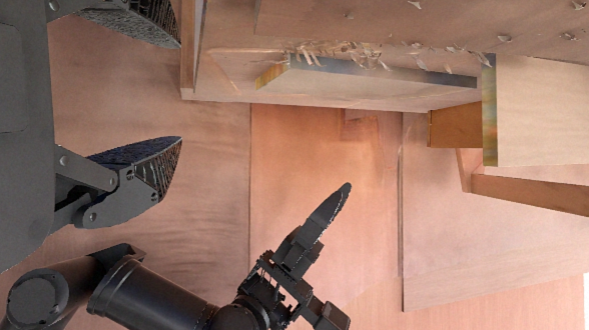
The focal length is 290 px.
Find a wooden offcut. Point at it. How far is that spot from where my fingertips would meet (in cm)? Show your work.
Where the fingertips would meet: pixel (177, 93), depth ~ 19.6 cm
Wooden offcut: pixel (529, 102), depth ~ 29.9 cm
Ahead = object depth - fingertip depth = 29.9 - 19.6 = 10.3 cm
Right of the fingertips ~ 31.9 cm
Down from the fingertips ~ -0.7 cm
Total distance = sqrt(ahead**2 + right**2 + down**2) = sqrt(10.3**2 + 31.9**2 + (-0.7)**2) = 33.5 cm
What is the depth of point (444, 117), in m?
0.669
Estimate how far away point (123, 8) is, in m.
0.118
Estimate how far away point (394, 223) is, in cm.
77.2
